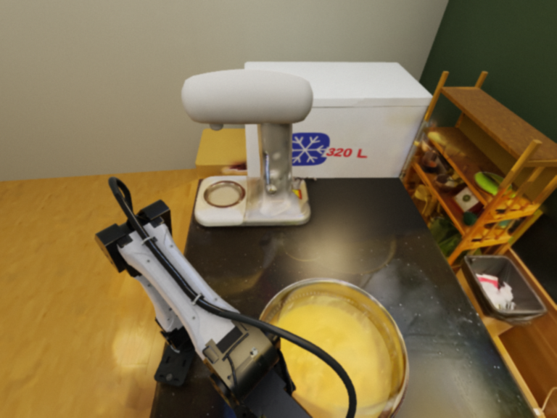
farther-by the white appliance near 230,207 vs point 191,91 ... 28.1 centimeters
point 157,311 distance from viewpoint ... 55.6 centimeters
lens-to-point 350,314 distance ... 67.8 centimeters
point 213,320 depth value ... 34.3 centimeters
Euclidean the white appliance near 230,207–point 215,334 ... 68.4 centimeters
